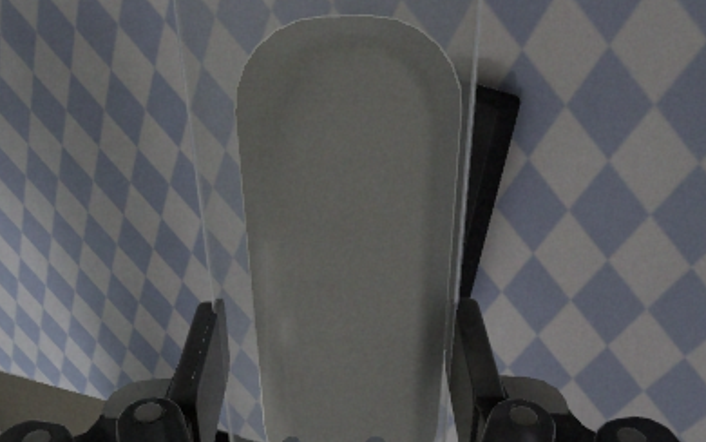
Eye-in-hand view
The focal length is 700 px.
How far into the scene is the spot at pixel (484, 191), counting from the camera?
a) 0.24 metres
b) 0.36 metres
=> b
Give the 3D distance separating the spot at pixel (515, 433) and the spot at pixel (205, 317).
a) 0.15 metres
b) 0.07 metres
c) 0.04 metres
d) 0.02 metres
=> b
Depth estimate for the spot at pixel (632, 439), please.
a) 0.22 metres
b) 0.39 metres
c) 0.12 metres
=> c
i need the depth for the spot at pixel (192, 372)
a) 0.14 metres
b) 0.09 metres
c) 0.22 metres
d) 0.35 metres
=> a
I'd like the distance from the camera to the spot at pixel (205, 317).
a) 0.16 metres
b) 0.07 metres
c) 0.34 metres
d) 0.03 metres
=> a
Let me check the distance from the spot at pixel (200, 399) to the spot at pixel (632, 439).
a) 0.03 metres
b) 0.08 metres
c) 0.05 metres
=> b
